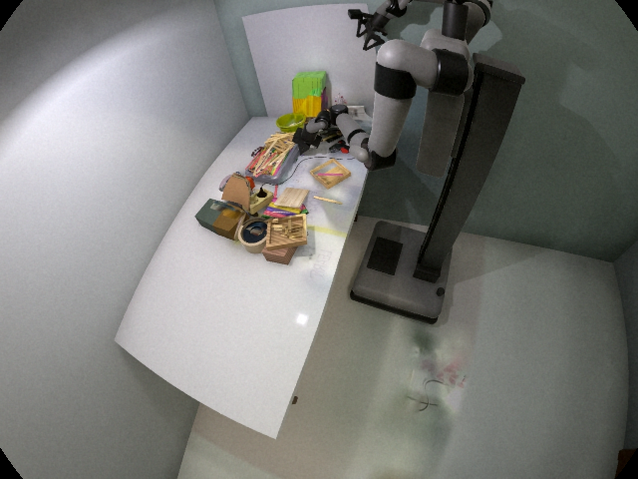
* **closer to viewer the green plastic bowl at pixel column 286, row 118 vs the brown box at pixel column 278, row 250:** the brown box
* **pixel column 311, row 455 depth from viewpoint:** 982 mm
* **camera depth of the beige power strip at pixel column 257, row 204:** 825 mm
* **greater camera distance (pixel column 373, row 192, pixel column 454, row 377):** pixel column 373, row 192
* **depth to pixel column 172, row 331:** 665 mm
* **3D distance between the green plastic bowl at pixel column 286, row 118 and the brown box at pixel column 278, row 250:** 665 mm
